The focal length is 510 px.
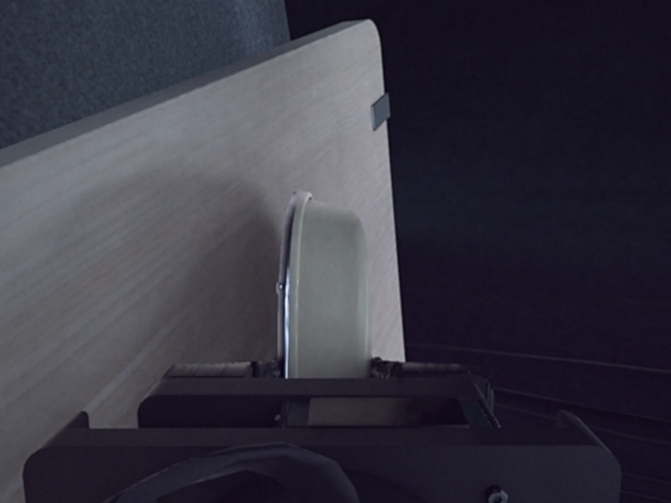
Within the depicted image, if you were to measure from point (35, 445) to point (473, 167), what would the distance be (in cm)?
138.9

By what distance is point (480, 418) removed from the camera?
9.4 centimetres

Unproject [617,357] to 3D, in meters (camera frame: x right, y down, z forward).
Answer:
(0.844, 0.319, 1.515)

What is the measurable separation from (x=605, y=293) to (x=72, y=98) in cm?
134.4

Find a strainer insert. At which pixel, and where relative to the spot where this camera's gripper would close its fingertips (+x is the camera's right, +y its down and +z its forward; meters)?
(313, 255), offset (-0.005, -0.046, -0.023)

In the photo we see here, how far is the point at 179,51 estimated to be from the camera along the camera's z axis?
112.3 cm

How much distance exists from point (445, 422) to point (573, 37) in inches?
56.65

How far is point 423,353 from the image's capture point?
1.879m

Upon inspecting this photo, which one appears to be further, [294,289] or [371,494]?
[294,289]

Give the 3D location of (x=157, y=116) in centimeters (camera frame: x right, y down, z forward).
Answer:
(-6.8, -5.1, 19.2)

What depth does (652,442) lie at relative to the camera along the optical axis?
1584 millimetres

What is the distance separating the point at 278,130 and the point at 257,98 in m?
0.026

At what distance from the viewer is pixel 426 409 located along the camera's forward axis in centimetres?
9.7

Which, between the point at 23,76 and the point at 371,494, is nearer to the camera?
the point at 371,494

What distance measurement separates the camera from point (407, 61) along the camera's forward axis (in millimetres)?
1451

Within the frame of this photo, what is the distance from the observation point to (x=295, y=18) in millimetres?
1526

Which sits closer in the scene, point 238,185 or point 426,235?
point 238,185

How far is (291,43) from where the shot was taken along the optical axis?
31.3cm
